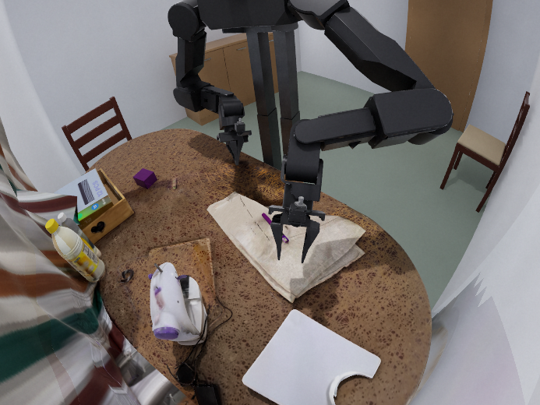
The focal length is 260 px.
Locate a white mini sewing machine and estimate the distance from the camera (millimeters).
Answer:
(171, 306), 472 millimeters

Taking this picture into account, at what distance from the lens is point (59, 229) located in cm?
57.5

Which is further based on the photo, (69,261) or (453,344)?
(69,261)

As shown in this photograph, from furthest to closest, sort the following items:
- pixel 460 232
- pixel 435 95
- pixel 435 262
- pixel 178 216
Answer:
pixel 460 232 → pixel 435 262 → pixel 178 216 → pixel 435 95

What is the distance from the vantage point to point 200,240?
0.800 m

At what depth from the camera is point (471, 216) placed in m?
1.594

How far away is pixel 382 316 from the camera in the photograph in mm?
571

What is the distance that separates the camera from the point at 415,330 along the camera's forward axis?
52.8cm

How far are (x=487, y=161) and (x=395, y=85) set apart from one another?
4.975ft

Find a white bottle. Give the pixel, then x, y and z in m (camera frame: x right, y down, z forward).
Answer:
(82, 262), at (-0.563, 0.181, 0.642)

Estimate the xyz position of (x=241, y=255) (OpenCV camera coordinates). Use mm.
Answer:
(-83, 154, 747)

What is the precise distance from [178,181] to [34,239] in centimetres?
59.8

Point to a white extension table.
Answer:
(299, 387)

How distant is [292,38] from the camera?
714 mm

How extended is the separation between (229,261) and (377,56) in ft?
2.098

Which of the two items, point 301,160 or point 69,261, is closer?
point 301,160

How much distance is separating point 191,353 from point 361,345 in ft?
1.315

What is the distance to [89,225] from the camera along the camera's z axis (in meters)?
0.777

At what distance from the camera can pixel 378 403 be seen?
1.394ft

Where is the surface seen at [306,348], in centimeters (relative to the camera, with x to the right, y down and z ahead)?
(7.8, 31.2, 50.0)
